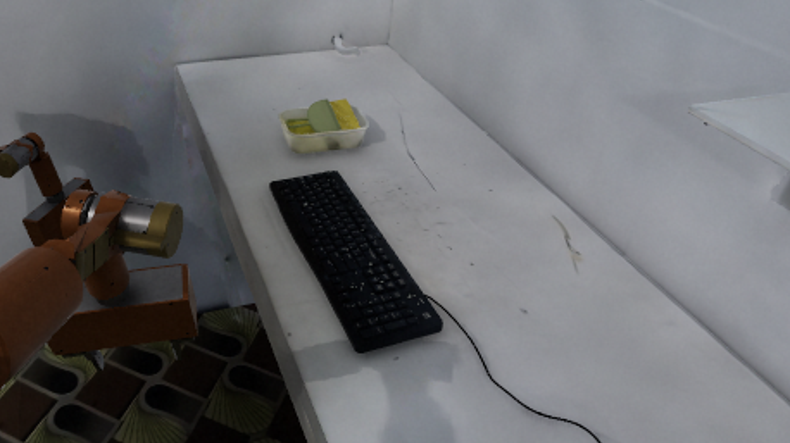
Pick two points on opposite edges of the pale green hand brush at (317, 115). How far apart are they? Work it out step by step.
Physical size ≈ 15.2 cm
Edges: (286, 119), (353, 112)
Size in the image = √((353 - 286)² + (119 - 112)²) = 67 px
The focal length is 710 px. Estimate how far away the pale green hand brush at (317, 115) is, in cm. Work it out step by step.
Distance from the camera = focal length · physical size / size in the image = 710 · 15.2 / 67 = 161.1 cm
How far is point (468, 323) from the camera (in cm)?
105.4
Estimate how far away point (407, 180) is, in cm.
140.1
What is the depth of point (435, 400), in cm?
92.6
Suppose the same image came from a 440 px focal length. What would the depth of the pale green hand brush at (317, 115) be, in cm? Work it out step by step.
Distance from the camera = focal length · physical size / size in the image = 440 · 15.2 / 67 = 99.8 cm
